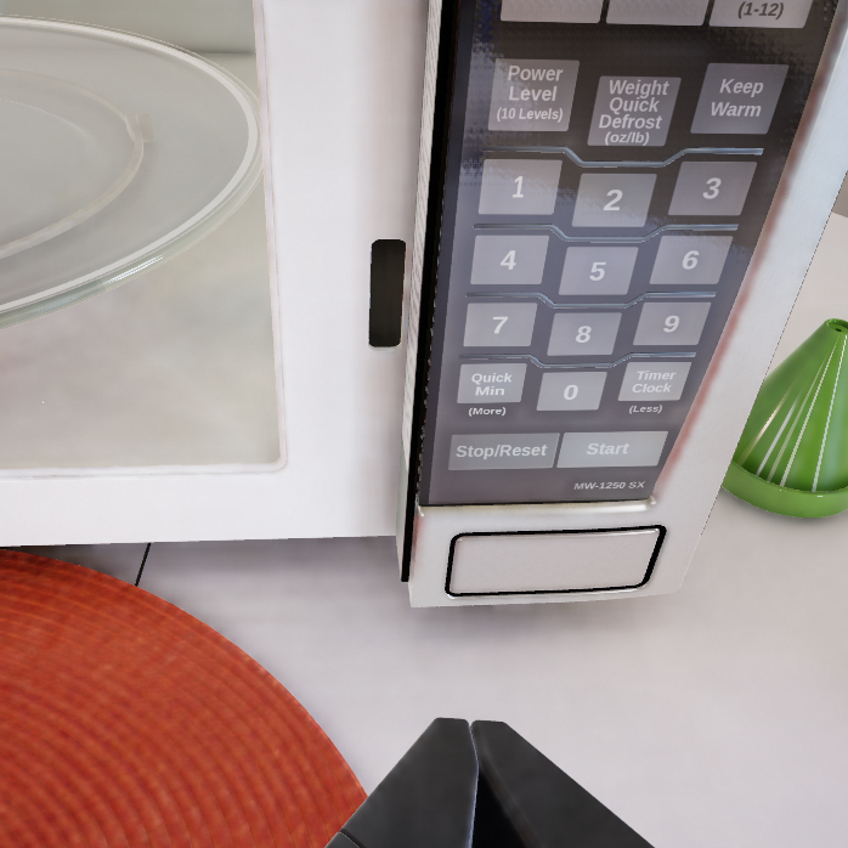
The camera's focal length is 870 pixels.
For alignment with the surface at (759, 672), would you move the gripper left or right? right
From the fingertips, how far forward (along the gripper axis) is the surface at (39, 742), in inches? 5.3 inches
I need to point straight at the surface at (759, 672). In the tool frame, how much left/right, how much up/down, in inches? 4.4 inches to the right; 2.8 inches down
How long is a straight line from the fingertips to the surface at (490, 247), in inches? 4.7 inches
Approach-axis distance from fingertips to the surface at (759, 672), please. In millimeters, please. 177 millimeters
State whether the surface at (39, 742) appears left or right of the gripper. left
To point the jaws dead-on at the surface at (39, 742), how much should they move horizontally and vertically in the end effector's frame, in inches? 4.6 inches to the left; 3.0 inches down
